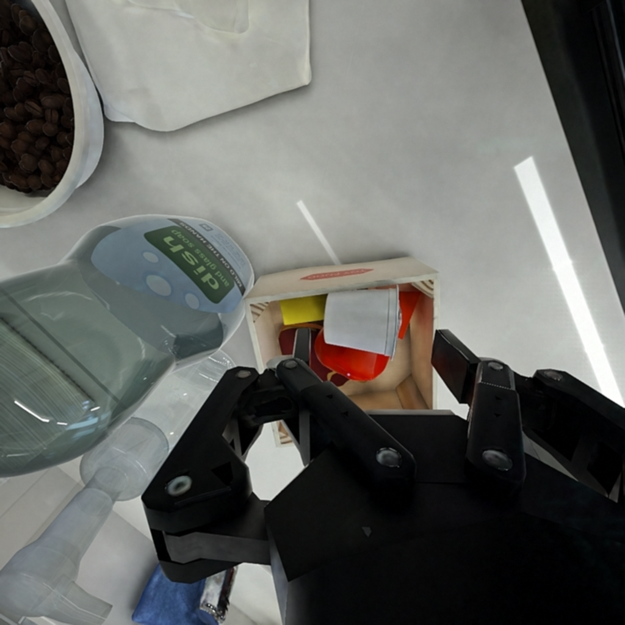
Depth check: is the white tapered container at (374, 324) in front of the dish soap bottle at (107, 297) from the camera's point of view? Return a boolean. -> false
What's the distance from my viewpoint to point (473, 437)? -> 7.7 centimetres
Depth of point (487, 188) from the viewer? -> 22.6 centimetres
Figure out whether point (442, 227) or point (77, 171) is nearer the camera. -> point (77, 171)
